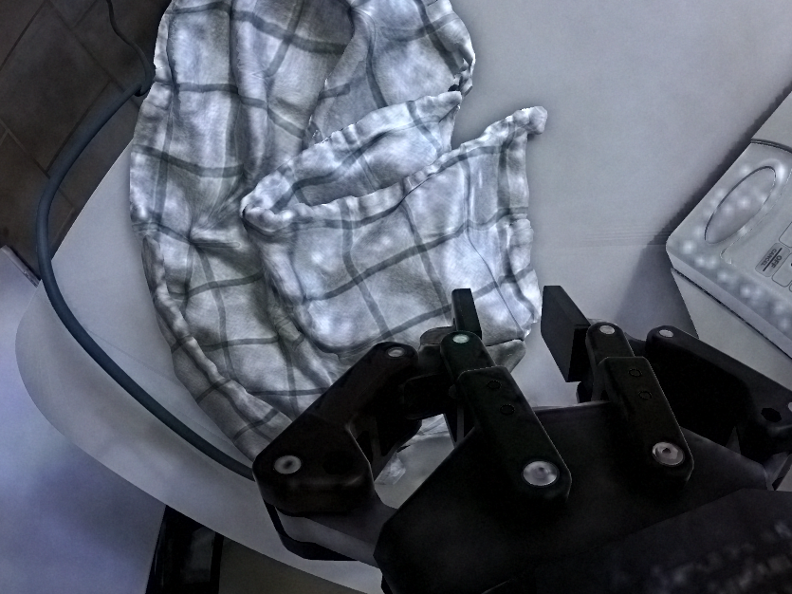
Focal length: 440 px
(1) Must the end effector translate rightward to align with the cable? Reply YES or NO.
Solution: NO
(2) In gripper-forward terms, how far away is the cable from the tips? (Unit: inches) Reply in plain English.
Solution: Roughly 0.7 inches ahead of the tips.
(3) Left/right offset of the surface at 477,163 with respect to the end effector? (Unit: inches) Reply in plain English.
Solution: 0.2 inches to the left or so.
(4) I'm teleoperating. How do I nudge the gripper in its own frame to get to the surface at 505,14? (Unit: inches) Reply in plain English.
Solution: 0.3 inches to the right, 5.0 inches up and 2.5 inches forward to reach the surface at 505,14.
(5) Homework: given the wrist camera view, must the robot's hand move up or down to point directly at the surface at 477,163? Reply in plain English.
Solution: In the picture, up.
